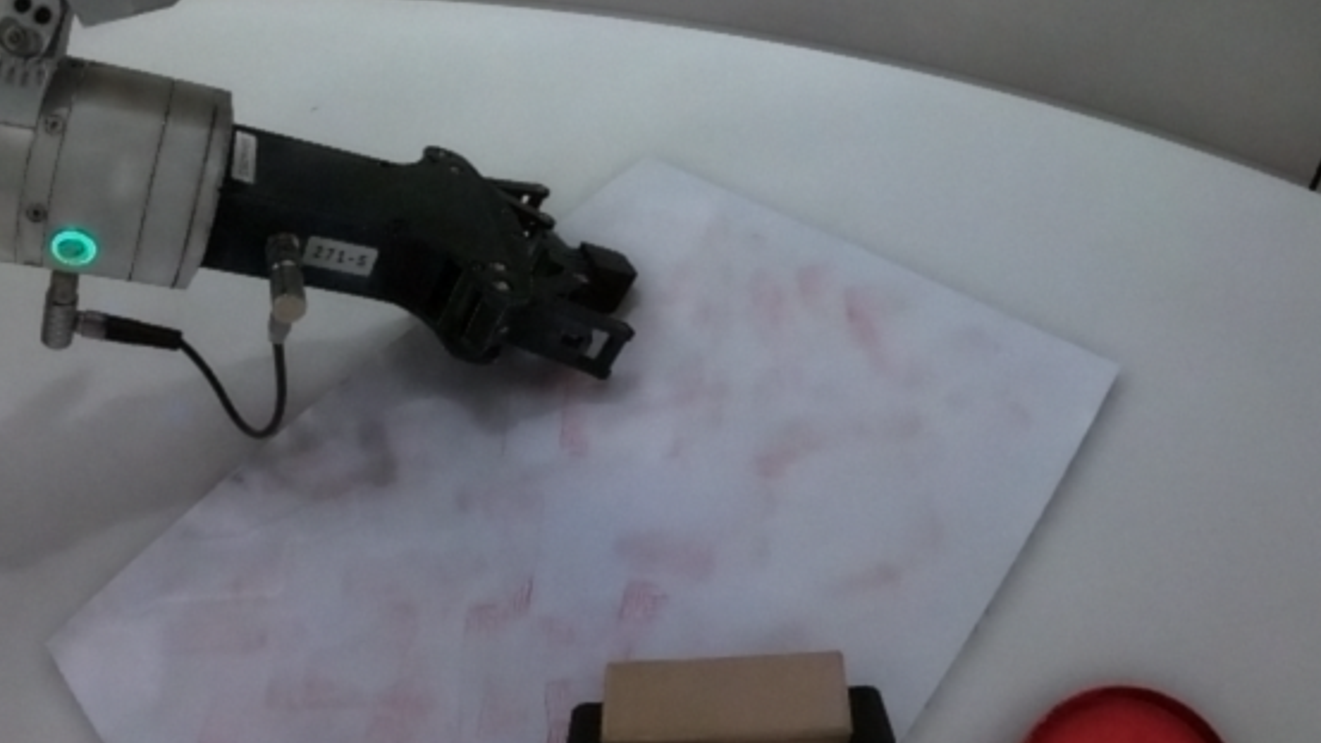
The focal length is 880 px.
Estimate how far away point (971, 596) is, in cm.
22.8
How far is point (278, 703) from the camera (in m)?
0.205
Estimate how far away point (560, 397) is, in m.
0.277
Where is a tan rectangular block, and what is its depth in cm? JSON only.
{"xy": [779, 720], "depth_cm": 15.2}
